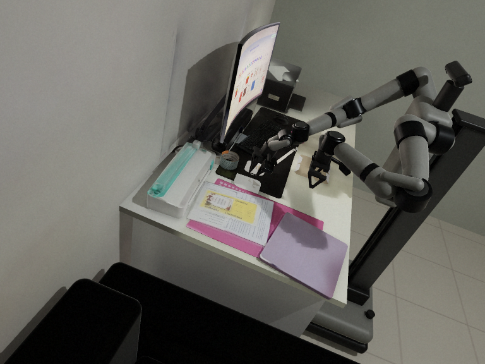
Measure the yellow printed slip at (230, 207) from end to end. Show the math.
Real size ≈ 21.8 cm
Opposite edges: (202, 198), (259, 216)
Size in pixels = √((259 - 202)² + (216 - 198)²) = 60 px
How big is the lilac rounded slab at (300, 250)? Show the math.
Real size ≈ 24.9 cm
Opposite edges: (272, 234), (339, 273)
Size in pixels = √((339 - 272)² + (273 - 234)²) = 78 px
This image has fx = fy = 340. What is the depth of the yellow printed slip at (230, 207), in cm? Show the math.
Depth = focal length × real size / size in pixels = 340 × 21.8 / 60 = 123.5 cm
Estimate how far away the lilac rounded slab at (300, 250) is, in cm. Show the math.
Depth = focal length × real size / size in pixels = 340 × 24.9 / 78 = 108.5 cm
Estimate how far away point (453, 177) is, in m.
1.26
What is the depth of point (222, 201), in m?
1.24
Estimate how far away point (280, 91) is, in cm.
189.6
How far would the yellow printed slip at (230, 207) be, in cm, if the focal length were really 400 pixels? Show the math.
Depth = focal length × real size / size in pixels = 400 × 21.8 / 60 = 145.3 cm
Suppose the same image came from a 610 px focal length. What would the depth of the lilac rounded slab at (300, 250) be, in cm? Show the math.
Depth = focal length × real size / size in pixels = 610 × 24.9 / 78 = 194.7 cm
